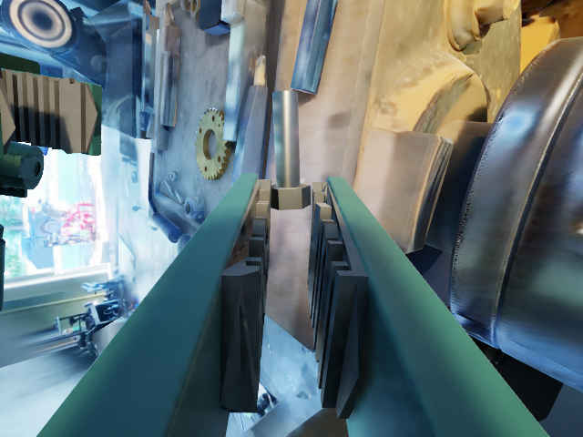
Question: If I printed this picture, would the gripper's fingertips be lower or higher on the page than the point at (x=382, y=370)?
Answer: higher

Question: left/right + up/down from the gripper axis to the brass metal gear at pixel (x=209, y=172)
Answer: 9.1 cm to the left, then 5.8 cm down

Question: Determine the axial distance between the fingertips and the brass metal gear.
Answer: 26.9 cm

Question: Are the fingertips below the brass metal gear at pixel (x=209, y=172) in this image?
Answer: yes

